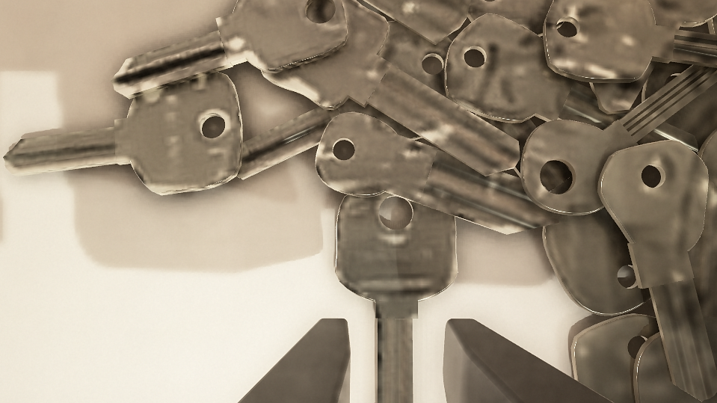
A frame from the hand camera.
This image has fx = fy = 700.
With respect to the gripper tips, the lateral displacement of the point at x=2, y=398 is 71 mm left.
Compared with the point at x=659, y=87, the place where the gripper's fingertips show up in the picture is lower.
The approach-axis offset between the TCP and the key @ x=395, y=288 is 23 mm.
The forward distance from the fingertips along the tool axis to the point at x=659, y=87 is 35 mm.
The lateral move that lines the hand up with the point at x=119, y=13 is 52 mm left.
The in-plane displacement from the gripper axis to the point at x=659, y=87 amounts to 53 mm right and 35 mm up.
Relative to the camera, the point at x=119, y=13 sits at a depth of 141 mm.
